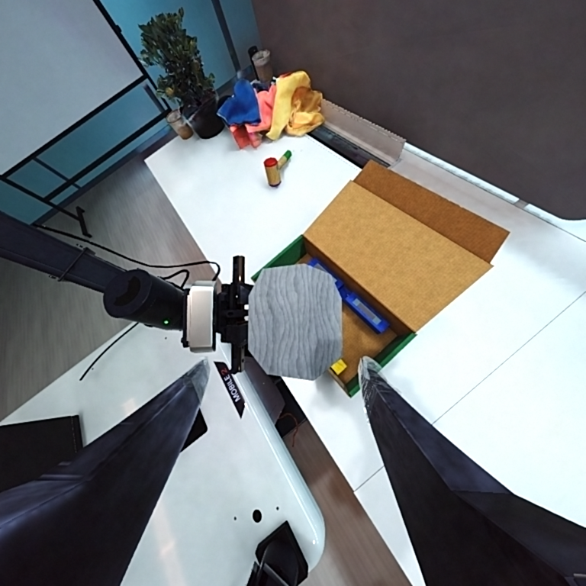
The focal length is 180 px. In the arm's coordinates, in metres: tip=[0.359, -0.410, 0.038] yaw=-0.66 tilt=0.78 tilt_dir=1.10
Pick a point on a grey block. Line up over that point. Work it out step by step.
Grey block: at (290, 303)
Spot straight below the gripper: (296, 364)
Gap right in the picture: about -0.003 m
Gap up in the picture: about 0.046 m
Picture right, in the arm's axes = (cos(yaw), sin(yaw)) = (cos(-0.66), sin(-0.66)) = (0.790, -0.613)
Picture up, in the arm's axes = (-sin(yaw), cos(yaw)) = (0.613, 0.790)
Move = gap right * picture right + gap up * picture up = -0.003 * (0.790, -0.613) + 0.046 * (0.613, 0.790) = (0.026, 0.038) m
New position = tip + move = (0.359, -0.410) + (0.026, 0.038) = (0.385, -0.372) m
Length of the move = sqrt(0.026^2 + 0.038^2) = 0.046 m
Lined up before the move (within 0.02 m)? 0.046 >= 0.02, so no
